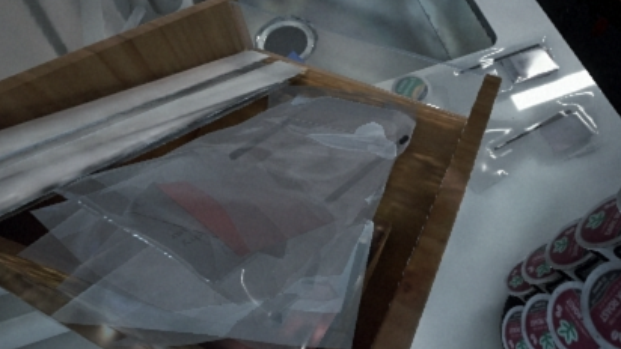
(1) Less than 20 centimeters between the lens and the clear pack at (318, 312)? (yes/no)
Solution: yes
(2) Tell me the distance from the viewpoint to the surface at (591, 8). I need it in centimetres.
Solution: 78.2
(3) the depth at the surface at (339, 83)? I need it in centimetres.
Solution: 28.2
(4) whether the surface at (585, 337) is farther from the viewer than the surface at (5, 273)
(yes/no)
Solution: yes
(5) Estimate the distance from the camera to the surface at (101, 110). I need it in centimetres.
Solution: 18.8
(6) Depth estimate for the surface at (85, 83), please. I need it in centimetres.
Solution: 19.0
